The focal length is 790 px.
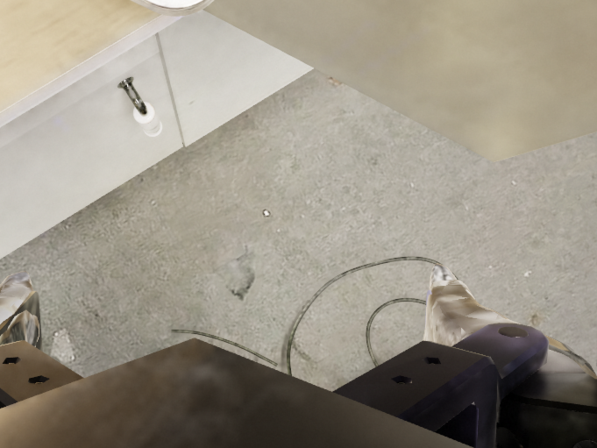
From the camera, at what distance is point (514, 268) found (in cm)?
140.6

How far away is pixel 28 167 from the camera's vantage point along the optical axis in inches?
28.62

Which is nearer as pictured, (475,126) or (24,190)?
(475,126)

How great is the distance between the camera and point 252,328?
53.20 inches

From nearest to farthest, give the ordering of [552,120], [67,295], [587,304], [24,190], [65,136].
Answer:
[552,120] < [65,136] < [24,190] < [67,295] < [587,304]

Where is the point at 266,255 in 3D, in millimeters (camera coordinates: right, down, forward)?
(-56, 54, 1357)

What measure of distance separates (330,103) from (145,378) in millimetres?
1341

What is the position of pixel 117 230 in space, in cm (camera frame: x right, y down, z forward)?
(-30.8, 1.0, 132.9)

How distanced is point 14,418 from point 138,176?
130.7cm

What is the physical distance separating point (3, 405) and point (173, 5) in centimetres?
16.6

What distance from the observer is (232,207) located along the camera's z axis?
1352 millimetres

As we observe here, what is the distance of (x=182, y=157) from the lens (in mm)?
1345

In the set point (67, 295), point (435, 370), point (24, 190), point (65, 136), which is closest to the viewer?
point (435, 370)

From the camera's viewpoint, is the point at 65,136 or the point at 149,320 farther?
the point at 149,320

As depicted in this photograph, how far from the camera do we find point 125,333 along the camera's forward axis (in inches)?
52.23

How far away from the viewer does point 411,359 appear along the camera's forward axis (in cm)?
11.5

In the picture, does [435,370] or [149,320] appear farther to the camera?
[149,320]

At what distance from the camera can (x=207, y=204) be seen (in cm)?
134.8

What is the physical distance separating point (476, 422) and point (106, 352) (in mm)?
1270

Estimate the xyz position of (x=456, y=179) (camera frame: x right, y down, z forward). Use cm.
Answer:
(27.4, -7.8, 139.8)

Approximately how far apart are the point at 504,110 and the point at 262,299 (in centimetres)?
109.8

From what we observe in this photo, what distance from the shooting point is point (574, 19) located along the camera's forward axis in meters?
0.194

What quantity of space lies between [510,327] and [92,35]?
0.375m
